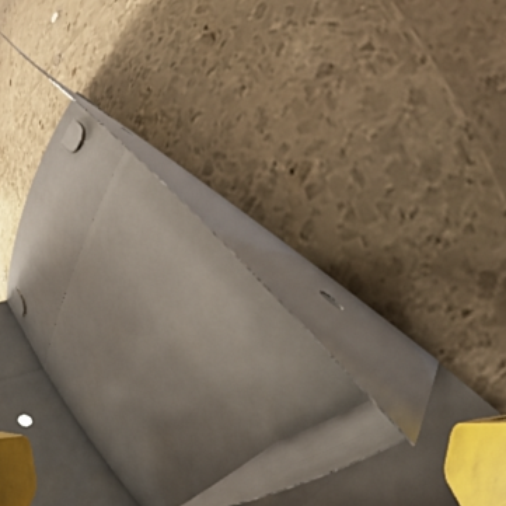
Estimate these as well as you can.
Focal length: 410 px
Cam-frame TCP up/down to face the spot at pixel x=407, y=39 - up
sideways move to the spot at pixel x=407, y=39 - 3in right
